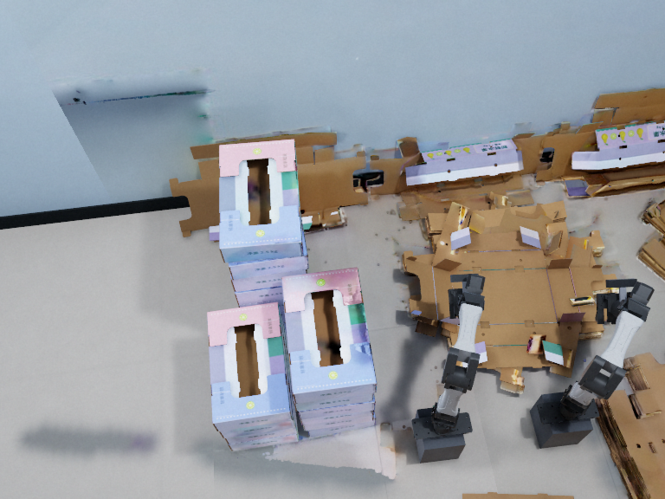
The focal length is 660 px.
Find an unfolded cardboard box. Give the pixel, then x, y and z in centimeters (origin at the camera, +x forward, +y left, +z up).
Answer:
[506, 308], at (262.7, -69.6, -23.7)

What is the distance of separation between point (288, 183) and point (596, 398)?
1378 millimetres

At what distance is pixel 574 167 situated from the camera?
2.92 m

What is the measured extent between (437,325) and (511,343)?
0.29m

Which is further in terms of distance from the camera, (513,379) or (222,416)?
(513,379)

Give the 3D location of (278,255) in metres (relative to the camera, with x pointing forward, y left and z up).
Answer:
(2.043, 0.168, -0.018)

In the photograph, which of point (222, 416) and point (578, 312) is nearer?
point (222, 416)

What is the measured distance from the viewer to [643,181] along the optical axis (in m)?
2.98

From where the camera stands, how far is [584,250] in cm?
276.0

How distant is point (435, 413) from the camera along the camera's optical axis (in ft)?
7.09

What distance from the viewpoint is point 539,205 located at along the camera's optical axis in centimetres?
286.7

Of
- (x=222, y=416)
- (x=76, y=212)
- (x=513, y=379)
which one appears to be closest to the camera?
(x=222, y=416)

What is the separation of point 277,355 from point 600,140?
1.69 meters

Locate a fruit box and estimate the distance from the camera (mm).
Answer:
(314, 346), 2019 mm

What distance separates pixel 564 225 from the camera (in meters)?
2.81

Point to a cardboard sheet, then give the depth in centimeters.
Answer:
(644,139), 284.5 centimeters

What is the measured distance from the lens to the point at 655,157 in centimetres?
287.3

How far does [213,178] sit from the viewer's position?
280.7 centimetres

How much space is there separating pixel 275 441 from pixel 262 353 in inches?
15.53

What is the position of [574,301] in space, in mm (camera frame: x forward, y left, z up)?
(2606, -957, -207)
